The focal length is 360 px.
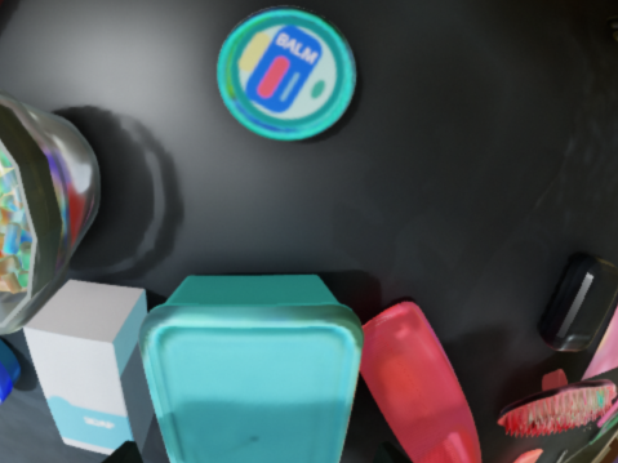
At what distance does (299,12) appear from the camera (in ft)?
0.319

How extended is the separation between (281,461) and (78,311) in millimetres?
97

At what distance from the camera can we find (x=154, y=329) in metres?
0.093

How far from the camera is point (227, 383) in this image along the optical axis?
0.104 m

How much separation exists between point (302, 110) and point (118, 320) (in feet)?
0.314

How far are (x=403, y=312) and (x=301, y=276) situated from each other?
0.045 metres

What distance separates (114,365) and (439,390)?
0.147 metres

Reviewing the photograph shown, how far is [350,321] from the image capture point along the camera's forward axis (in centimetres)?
10.0

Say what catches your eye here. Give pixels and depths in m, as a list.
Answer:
- teal lidded container [281,386]: 0.107 m
- small black case [581,314]: 0.149 m
- teal plastic box [236,295]: 0.114 m
- small round tin [294,63]: 0.102 m

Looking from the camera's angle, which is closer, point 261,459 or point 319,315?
point 319,315

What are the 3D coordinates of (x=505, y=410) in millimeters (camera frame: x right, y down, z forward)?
(121, 107, 174)

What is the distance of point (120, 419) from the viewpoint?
109mm

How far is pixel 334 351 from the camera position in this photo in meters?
0.105

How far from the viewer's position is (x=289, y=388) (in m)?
0.107

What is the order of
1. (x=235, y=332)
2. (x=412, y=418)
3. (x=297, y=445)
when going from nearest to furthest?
1. (x=235, y=332)
2. (x=297, y=445)
3. (x=412, y=418)

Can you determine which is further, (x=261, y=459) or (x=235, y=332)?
(x=261, y=459)

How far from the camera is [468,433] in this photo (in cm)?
17.9

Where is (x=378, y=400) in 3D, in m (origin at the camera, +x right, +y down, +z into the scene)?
(0.036, 0.082, 0.158)
